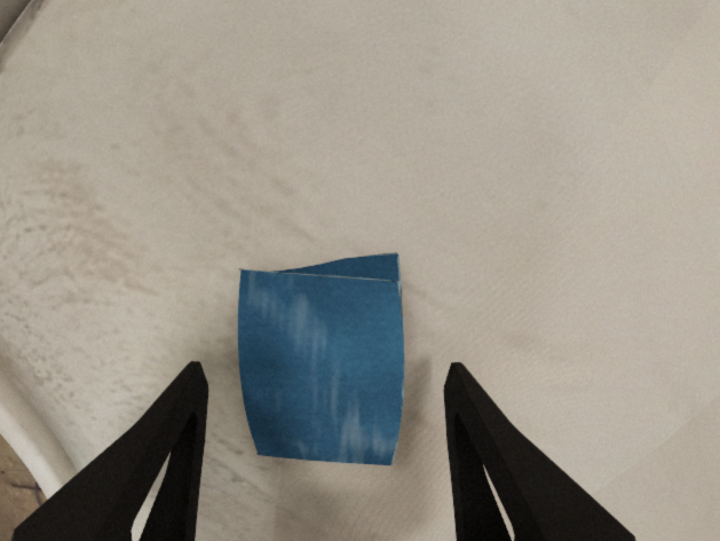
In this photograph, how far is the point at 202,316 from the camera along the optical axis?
142 mm

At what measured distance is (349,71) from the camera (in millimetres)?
126

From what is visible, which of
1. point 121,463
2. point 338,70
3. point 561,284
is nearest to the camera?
point 121,463

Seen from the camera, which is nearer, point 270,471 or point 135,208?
point 135,208

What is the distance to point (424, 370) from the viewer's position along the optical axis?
0.154 meters

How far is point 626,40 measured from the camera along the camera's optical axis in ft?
0.420

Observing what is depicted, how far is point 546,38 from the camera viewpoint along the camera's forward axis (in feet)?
0.417

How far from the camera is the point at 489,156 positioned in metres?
0.136

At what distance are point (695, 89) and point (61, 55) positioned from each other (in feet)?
0.777

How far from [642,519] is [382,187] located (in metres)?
0.241

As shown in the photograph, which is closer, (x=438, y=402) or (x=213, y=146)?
(x=213, y=146)

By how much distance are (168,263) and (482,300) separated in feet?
0.351

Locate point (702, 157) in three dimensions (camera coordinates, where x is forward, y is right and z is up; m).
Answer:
(0.141, 0.142, 0.050)

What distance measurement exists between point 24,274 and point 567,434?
230 mm

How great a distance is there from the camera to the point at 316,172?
0.133 m

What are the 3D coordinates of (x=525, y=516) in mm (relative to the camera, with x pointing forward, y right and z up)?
(72, 33, -47)

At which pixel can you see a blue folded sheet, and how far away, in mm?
(294, 355), 137 mm

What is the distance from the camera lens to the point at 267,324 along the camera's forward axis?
0.449 feet
